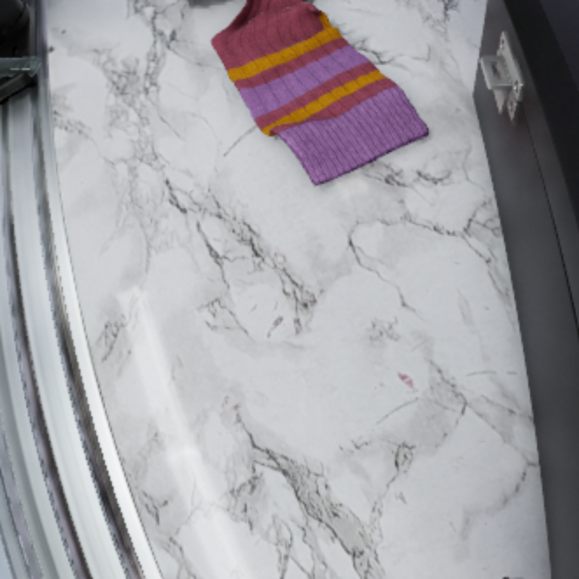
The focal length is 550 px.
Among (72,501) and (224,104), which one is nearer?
(72,501)

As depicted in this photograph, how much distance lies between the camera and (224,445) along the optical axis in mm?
253

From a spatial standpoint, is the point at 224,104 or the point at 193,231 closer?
the point at 193,231

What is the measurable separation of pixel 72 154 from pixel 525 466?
1.105 feet

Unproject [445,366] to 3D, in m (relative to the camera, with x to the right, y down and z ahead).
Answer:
(0.073, 0.037, 0.249)

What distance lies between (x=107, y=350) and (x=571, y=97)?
255 millimetres

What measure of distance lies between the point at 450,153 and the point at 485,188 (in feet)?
0.10

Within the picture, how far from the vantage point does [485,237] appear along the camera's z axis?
0.894ft

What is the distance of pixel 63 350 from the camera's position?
302mm

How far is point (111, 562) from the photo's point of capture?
0.793 ft

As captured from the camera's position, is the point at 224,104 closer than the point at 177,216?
No

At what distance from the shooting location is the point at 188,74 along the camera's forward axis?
0.36 meters

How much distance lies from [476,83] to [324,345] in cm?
18.0

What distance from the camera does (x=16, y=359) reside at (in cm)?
29.8

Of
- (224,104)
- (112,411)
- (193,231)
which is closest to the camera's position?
(112,411)

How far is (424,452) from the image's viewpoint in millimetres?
234

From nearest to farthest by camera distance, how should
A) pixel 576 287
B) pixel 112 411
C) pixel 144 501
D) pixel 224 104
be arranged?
pixel 576 287 → pixel 144 501 → pixel 112 411 → pixel 224 104

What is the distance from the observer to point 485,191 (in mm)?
284

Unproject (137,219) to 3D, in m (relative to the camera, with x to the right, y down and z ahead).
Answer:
(-0.092, -0.042, 0.317)

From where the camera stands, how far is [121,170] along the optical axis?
336 millimetres

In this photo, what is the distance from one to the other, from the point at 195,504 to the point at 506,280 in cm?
19.0

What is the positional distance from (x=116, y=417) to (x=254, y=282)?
101 mm

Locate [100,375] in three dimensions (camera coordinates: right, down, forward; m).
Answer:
(-0.102, 0.045, 0.280)
